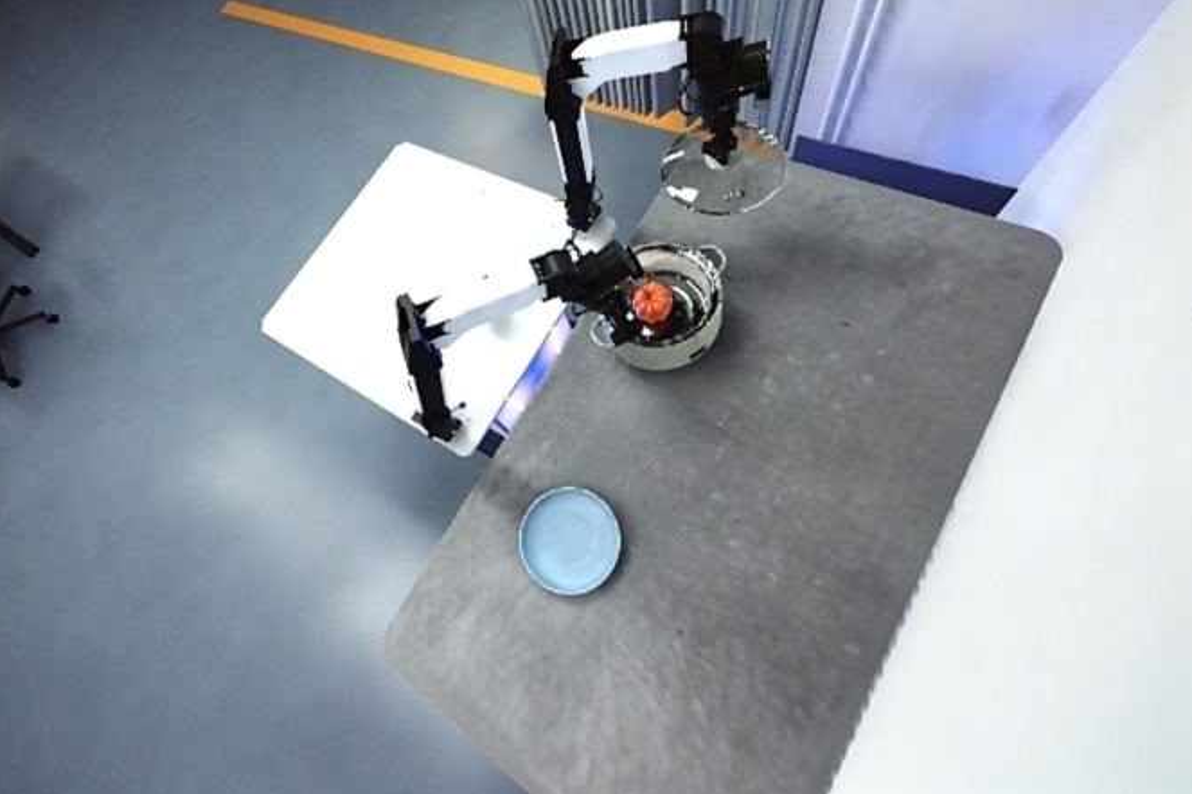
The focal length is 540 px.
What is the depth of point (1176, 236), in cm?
68.8
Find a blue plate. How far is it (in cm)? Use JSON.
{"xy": [576, 546], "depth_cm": 105.8}
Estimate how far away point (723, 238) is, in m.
1.225
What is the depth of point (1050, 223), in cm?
120.9
